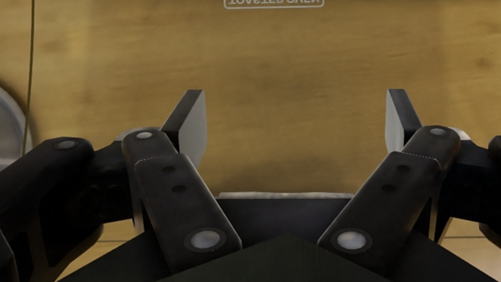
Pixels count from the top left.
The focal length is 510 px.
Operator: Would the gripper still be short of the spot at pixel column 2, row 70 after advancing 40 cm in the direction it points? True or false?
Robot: False.
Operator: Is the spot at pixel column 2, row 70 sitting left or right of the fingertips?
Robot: Left.
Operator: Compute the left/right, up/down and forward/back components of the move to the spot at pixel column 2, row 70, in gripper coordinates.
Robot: 21.2 cm left, 3.7 cm down, 16.9 cm forward.
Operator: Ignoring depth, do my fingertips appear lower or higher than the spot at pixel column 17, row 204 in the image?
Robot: Higher.
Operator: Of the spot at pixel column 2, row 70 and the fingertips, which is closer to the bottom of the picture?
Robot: The fingertips.
